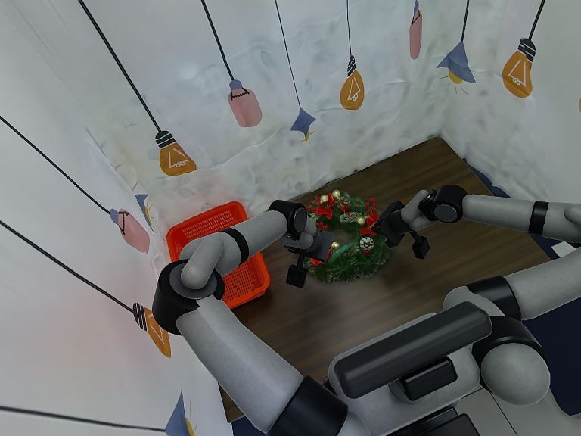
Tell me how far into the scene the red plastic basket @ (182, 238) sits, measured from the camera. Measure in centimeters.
Maybe 128.3 cm.

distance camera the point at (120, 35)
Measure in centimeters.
Approximately 76.5 cm.

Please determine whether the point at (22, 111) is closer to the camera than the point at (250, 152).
yes

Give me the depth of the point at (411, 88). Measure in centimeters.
114.7 cm, roughly.

